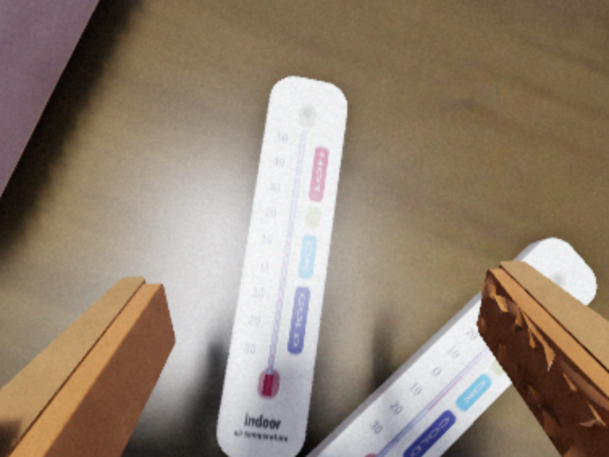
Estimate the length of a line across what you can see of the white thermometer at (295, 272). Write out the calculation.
True size ≈ 3.1 cm
Endpoints: (242, 265), (326, 277)
Size in pixels = √((326 - 242)² + (277 - 265)²) = 85 px
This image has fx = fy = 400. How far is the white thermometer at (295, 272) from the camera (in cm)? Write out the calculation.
Distance from the camera = focal length × true size / size in pixels = 400 × 3.1 / 85 = 14.6 cm
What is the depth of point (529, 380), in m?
0.05
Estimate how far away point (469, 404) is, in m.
0.15
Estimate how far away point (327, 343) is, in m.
0.15
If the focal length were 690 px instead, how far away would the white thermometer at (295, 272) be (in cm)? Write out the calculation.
Distance from the camera = focal length × true size / size in pixels = 690 × 3.1 / 85 = 25.2 cm
